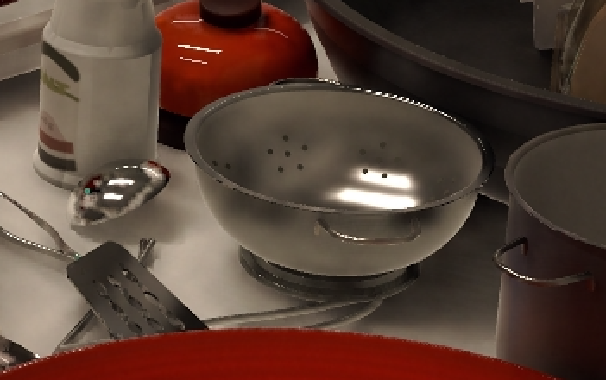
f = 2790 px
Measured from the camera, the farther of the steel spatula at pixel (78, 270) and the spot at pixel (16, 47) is the spot at pixel (16, 47).
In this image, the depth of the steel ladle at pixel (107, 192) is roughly 90 centimeters.
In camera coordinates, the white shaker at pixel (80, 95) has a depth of 92 centimeters.
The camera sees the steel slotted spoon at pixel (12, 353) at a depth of 82 centimeters.
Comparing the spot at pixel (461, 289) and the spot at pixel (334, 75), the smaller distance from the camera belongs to the spot at pixel (461, 289).
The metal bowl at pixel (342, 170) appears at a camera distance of 92 centimeters.
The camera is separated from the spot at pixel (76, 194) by 91 centimeters.
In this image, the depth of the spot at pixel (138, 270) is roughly 86 centimeters.
